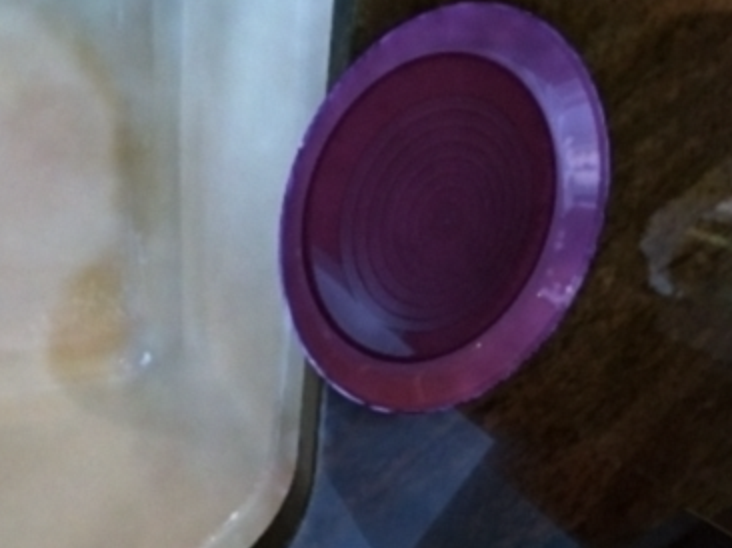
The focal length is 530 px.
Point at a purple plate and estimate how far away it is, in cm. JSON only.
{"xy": [445, 199], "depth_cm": 25.2}
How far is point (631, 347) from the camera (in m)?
0.391
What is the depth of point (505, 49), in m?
0.238
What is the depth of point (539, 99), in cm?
26.3
